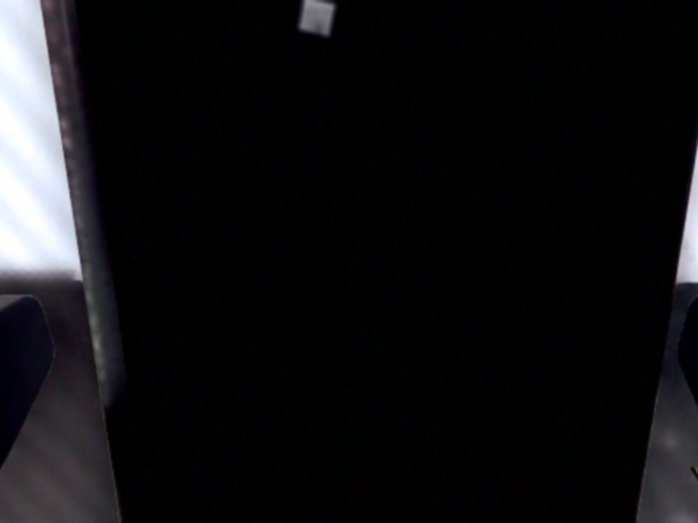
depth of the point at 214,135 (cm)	6.6
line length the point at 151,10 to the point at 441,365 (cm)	5.4
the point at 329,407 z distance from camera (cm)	7.5
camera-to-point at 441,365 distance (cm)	7.2
